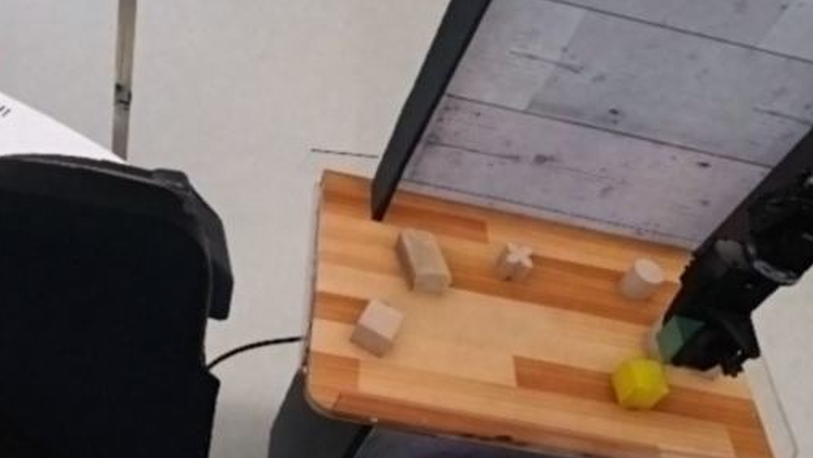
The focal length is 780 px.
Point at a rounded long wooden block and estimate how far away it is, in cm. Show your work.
Location: (415, 251)
Edge pixels: (409, 228), (433, 294)
Size in the image = √((433 − 409)² + (294 − 228)²) = 70 px
True size ≈ 6.1 cm
Distance = focal length × true size ÷ size in the image = 780 × 6.1 ÷ 70 = 68.0 cm
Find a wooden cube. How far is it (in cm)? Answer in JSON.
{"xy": [378, 330], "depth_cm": 60.5}
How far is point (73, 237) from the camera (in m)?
0.52
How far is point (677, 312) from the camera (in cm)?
59.5
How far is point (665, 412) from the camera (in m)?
0.65
